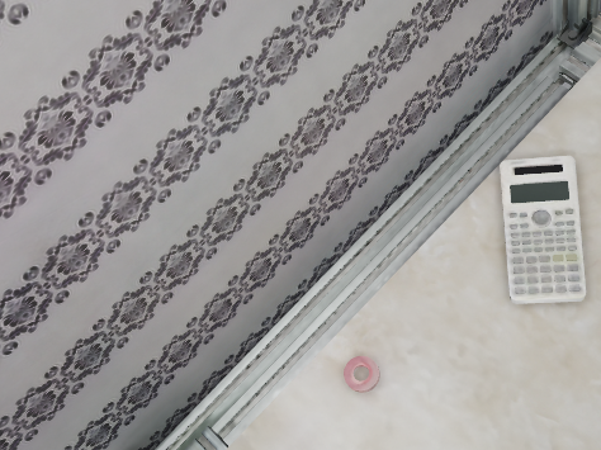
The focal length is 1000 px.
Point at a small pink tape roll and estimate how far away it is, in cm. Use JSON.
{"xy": [373, 382], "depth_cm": 103.3}
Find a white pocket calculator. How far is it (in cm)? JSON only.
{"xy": [531, 228], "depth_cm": 105.2}
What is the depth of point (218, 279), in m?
1.00
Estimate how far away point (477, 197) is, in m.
1.10
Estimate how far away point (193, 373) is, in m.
1.09
